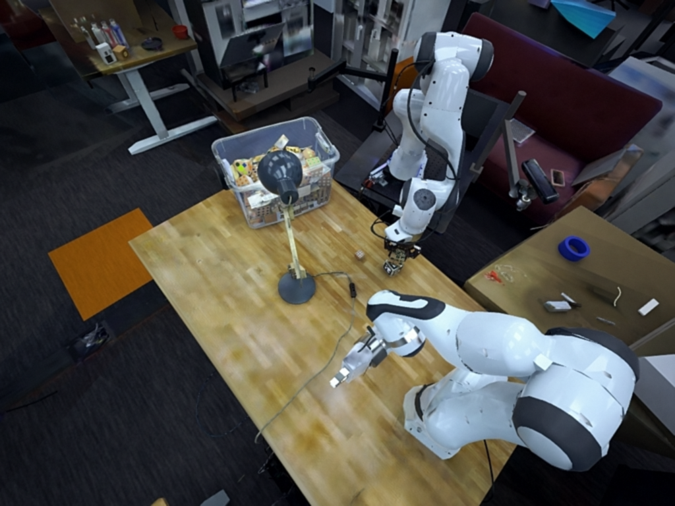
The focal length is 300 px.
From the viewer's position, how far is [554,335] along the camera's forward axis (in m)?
0.492

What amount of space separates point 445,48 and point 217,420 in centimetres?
186.8

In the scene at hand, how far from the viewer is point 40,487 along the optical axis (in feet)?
4.636

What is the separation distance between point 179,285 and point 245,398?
50.8cm

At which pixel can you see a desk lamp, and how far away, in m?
(275, 175), 0.953 m

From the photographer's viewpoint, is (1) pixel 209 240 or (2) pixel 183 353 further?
(2) pixel 183 353

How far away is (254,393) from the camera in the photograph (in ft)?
3.338

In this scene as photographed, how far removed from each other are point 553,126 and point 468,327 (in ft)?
7.948

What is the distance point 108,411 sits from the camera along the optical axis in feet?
5.198

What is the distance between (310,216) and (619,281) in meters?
1.349

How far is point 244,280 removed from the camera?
4.006 ft

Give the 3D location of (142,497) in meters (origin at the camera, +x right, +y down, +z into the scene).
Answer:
(-0.912, 1.139, 1.421)

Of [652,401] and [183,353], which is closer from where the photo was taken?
[652,401]

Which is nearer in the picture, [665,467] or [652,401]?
[652,401]

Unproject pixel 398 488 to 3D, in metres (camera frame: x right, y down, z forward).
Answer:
(0.183, 0.707, 0.913)

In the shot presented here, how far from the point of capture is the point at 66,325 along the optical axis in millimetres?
1789

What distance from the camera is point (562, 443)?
1.258ft

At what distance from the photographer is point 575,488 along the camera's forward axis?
1.552 meters
